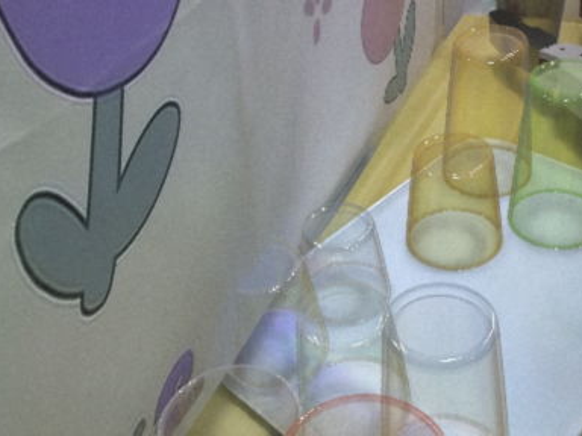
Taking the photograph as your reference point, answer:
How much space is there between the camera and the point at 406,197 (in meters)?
0.702

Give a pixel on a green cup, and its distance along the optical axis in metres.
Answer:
(541, 212), 0.604 metres

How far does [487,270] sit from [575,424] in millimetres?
158

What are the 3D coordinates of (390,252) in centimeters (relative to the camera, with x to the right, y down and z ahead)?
(8.6, 2.9, 64.7)

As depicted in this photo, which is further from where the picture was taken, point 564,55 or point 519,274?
point 564,55

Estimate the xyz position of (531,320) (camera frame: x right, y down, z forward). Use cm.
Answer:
(18.2, 7.7, 56.4)

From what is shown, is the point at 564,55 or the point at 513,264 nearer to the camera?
the point at 513,264

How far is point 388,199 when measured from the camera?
0.698m

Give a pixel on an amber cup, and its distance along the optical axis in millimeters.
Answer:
[444,171], 573 millimeters

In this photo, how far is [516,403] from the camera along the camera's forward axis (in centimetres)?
50.8

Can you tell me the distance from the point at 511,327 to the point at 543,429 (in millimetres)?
91

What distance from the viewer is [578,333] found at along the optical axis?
0.548 metres

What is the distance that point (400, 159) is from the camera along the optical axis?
76.0cm

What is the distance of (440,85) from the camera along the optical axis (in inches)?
34.05

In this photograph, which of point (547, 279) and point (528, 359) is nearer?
point (528, 359)

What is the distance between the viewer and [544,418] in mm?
496

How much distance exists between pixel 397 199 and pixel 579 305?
197mm

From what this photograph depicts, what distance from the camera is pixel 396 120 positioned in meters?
0.820

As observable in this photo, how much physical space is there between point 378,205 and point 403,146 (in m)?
0.113
